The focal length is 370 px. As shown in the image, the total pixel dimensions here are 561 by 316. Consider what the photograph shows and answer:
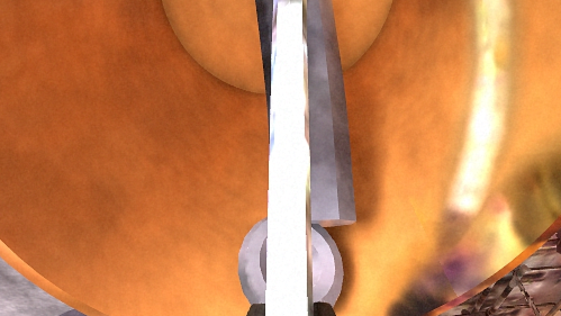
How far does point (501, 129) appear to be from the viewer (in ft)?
0.53

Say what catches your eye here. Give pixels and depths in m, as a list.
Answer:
- thin white rod (292, 308): 0.076 m

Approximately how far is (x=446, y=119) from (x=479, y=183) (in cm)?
4.3

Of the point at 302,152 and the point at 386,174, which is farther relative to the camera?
the point at 386,174

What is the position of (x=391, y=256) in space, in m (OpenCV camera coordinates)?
(0.055, 0.049, 0.181)

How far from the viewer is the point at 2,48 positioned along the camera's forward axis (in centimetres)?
12.0

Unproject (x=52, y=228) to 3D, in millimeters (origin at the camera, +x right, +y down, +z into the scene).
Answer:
(-83, 26, 135)

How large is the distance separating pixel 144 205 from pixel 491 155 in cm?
16.2

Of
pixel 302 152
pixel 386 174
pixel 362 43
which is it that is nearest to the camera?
pixel 302 152

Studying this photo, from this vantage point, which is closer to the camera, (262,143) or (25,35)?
(25,35)

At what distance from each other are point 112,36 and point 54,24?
0.05 m

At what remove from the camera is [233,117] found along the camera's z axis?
26.8 cm

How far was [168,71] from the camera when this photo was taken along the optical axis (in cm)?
24.2

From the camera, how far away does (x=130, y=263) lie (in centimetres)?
15.8

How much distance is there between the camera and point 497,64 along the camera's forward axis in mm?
167

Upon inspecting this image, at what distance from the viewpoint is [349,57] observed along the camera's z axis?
28.7cm

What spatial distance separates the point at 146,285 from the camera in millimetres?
157

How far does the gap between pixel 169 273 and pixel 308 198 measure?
4.13 inches
